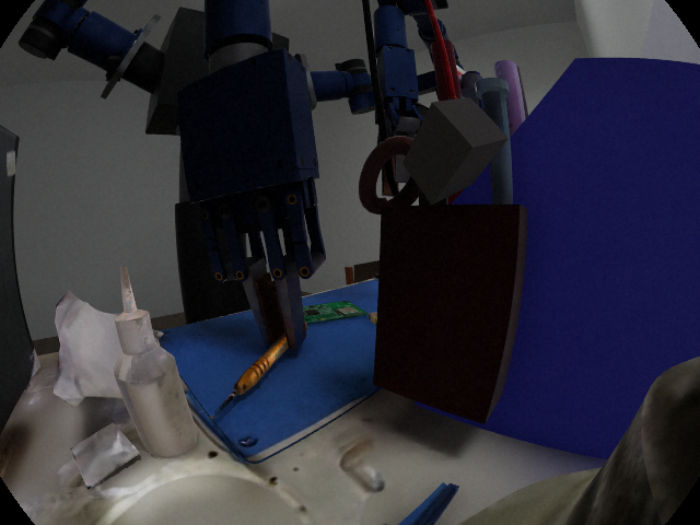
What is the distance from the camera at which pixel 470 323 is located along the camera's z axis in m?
0.09

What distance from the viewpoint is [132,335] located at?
84 mm

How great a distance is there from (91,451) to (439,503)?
151mm

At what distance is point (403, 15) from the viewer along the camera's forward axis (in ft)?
0.99

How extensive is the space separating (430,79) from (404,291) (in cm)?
73.2

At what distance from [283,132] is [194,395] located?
16.0 cm

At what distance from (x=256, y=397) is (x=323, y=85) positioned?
0.75 m

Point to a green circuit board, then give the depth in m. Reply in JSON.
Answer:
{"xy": [330, 311], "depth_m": 0.299}

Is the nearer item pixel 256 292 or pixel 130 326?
pixel 130 326

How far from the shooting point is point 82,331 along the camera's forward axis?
10.0 cm

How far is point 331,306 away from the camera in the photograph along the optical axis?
0.32 metres

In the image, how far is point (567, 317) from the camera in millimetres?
84

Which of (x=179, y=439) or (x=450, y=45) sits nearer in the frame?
(x=179, y=439)

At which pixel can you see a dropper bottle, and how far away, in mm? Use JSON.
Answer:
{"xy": [142, 396], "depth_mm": 81}

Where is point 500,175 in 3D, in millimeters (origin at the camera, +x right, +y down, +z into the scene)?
(54, -31, 88)

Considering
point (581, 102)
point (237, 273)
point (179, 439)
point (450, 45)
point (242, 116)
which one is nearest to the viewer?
point (581, 102)

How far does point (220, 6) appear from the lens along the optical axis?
114mm

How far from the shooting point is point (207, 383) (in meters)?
0.15

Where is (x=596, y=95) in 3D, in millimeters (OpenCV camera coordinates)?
(90, -61, 62)

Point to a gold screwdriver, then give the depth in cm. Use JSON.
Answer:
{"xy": [240, 387], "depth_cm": 13.7}
